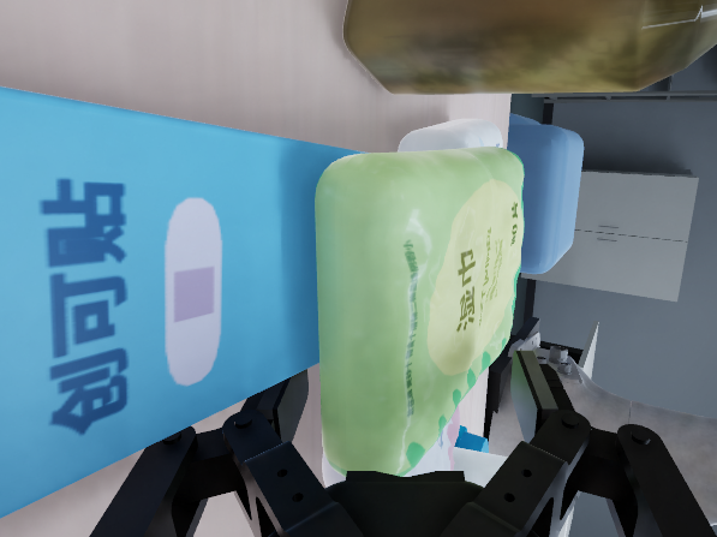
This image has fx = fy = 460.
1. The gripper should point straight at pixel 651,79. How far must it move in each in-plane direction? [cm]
9.5 to the right; 10.8 up
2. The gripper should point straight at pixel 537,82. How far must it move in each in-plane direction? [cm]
5.4 to the right; 10.7 up
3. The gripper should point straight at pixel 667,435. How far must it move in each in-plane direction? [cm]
26.2 to the right; 23.6 down
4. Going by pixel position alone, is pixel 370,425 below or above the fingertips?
below
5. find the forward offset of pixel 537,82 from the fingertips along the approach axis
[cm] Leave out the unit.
5.1
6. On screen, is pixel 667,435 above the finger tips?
no
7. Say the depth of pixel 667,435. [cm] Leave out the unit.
48.1
